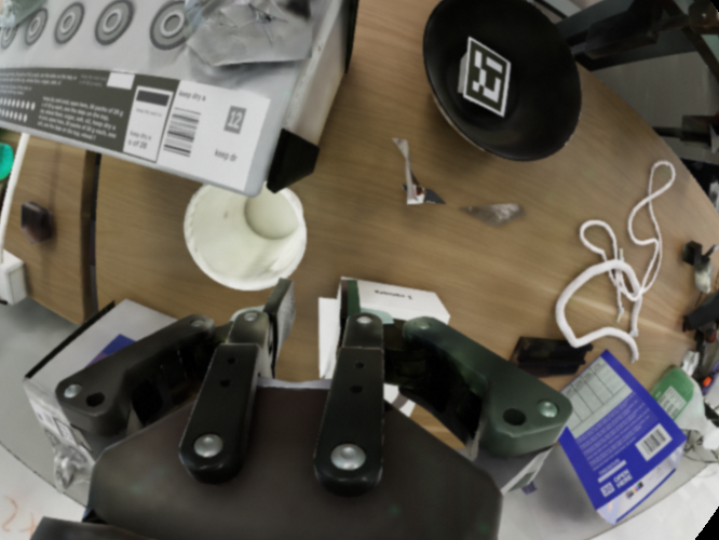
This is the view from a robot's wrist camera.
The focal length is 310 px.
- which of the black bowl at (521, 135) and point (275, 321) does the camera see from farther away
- I'd go with the black bowl at (521, 135).
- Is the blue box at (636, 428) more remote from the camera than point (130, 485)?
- Yes
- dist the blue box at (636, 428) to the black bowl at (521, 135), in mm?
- Estimated: 435 mm.
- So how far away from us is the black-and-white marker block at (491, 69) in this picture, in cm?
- Estimated at 24.9 cm.
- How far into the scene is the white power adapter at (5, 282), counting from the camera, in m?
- Maybe 0.261 m.
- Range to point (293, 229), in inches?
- It's about 12.2 in away.
